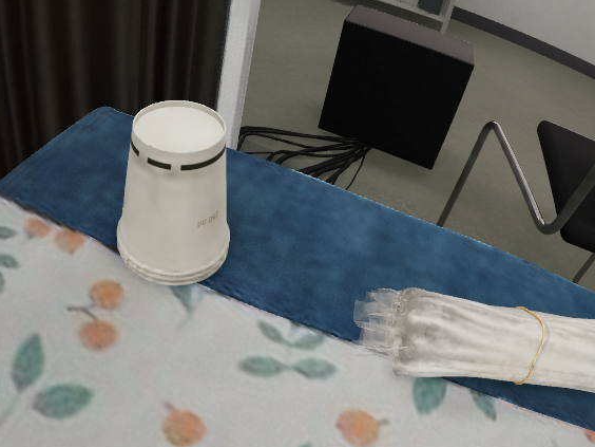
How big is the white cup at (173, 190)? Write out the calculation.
Actual size ≈ 11.4 cm
Edges: (173, 100), (173, 285)
Apparent size = 285 - 100 = 185 px
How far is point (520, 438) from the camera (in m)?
0.267
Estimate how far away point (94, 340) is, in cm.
29.2
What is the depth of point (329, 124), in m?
1.768
